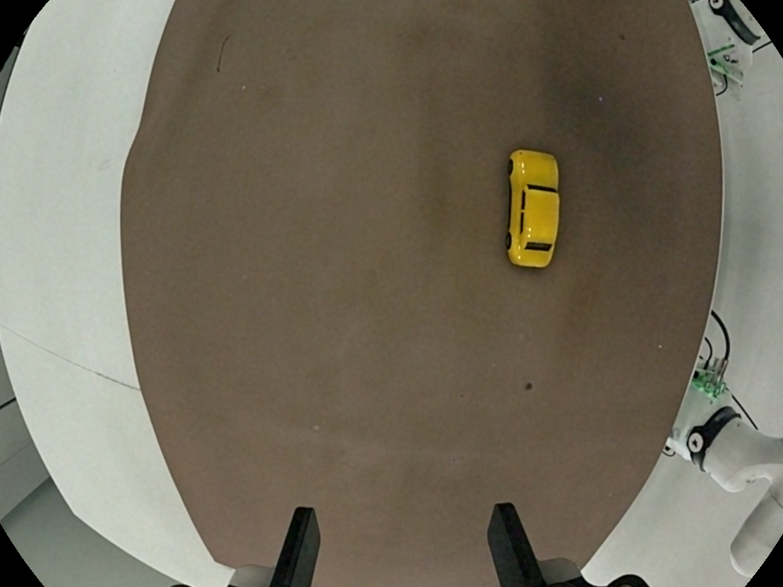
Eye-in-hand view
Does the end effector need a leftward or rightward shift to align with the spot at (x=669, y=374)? Right
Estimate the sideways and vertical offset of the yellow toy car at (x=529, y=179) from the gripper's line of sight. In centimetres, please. Right by 11.3 centimeters / up by 15.6 centimeters
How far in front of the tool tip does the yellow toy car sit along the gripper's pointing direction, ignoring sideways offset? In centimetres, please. 17.3 centimeters
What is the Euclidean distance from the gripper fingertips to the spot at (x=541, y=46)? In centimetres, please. 40.1 centimeters
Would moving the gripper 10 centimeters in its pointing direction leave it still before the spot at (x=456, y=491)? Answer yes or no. Yes
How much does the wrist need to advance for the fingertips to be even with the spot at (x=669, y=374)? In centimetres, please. 20.0 centimeters
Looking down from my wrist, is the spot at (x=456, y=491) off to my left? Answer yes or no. No
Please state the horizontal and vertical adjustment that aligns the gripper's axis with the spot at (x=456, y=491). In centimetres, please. Right by 7.6 centimeters / down by 20.8 centimeters
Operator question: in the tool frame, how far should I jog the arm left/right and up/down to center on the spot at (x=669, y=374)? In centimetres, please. Right by 37.3 centimeters / down by 5.9 centimeters
